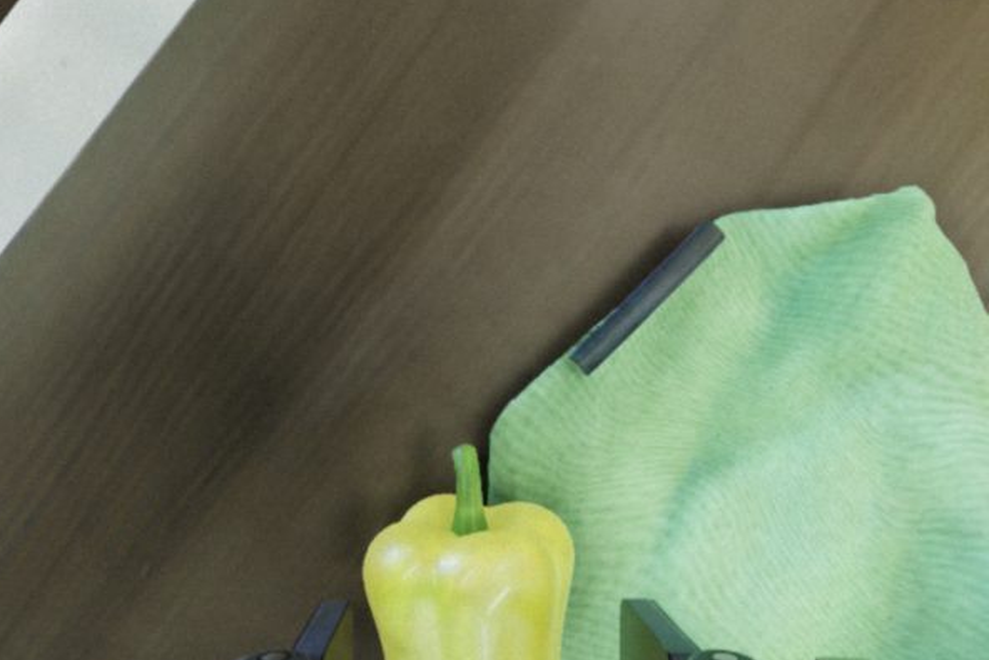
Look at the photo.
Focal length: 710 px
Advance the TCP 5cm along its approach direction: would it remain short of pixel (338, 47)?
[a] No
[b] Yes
[a]
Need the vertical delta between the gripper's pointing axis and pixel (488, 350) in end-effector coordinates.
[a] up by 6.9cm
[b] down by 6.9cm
[a]
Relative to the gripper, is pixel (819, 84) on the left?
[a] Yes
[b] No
[b]
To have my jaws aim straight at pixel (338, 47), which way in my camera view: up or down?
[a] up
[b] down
[a]
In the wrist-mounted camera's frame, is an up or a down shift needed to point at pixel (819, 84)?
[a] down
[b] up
[b]
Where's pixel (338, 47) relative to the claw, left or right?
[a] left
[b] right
[a]
